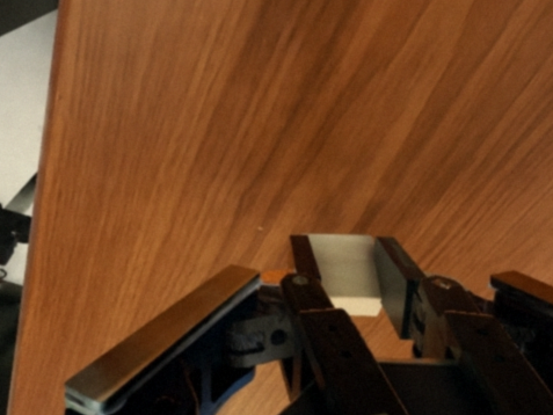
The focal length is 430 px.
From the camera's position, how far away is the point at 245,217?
203mm

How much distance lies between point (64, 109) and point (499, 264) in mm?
215

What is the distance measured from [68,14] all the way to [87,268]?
132 mm

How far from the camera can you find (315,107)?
0.169m

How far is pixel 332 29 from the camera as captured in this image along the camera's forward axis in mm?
151

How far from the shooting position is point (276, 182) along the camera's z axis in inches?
7.52

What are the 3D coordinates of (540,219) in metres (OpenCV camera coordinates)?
(0.119, 0.005, 0.203)

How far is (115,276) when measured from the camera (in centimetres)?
22.8

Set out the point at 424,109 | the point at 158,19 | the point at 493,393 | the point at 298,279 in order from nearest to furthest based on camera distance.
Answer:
the point at 493,393, the point at 298,279, the point at 158,19, the point at 424,109

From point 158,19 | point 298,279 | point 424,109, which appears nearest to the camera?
point 298,279

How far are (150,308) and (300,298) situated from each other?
154mm

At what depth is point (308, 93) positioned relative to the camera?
166 millimetres

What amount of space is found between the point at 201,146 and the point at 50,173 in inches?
2.86

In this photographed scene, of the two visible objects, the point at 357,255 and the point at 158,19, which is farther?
the point at 357,255

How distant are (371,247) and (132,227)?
11.4 cm

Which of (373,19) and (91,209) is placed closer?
(373,19)

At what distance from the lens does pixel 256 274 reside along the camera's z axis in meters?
0.120

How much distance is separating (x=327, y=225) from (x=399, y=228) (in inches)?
1.33

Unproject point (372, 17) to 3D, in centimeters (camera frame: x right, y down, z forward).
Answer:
(3.4, -6.7, 14.9)

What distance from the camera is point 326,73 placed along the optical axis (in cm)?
16.1

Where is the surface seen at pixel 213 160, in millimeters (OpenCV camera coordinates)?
(-28, -21, 184)

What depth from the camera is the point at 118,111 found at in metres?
0.170

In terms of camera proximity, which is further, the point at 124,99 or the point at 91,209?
the point at 91,209
